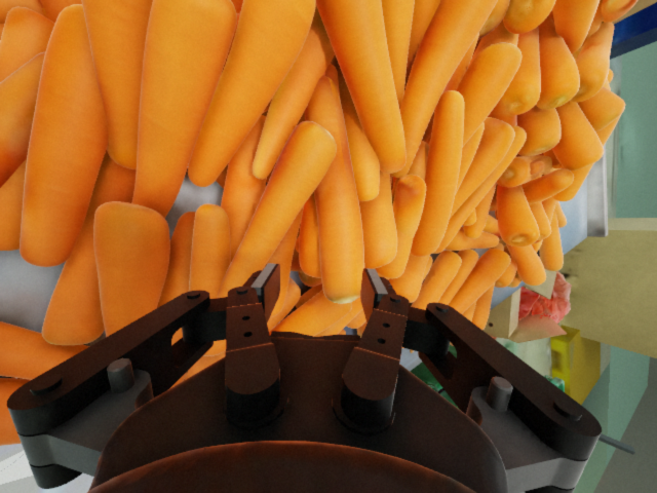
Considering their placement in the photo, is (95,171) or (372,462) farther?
(95,171)

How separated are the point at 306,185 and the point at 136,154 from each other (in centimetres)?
13.5

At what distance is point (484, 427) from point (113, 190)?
0.278 m

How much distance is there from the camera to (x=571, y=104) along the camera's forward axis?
34.0cm

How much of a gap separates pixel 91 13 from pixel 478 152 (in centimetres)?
36.7

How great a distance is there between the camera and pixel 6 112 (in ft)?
0.518

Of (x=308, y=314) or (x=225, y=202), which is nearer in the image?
(x=225, y=202)

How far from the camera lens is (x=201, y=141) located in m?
0.194

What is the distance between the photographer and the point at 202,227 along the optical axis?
0.655ft

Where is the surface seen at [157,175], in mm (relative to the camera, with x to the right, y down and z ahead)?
(-133, -56, 192)

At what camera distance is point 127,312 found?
0.651 ft

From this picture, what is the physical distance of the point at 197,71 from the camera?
0.498ft

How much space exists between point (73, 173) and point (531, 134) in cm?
49.6

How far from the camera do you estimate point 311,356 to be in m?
0.074

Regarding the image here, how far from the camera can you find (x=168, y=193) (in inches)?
8.16

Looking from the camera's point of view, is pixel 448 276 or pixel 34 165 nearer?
pixel 34 165

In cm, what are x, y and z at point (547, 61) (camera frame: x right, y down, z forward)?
(26.8, -22.6, 30.2)
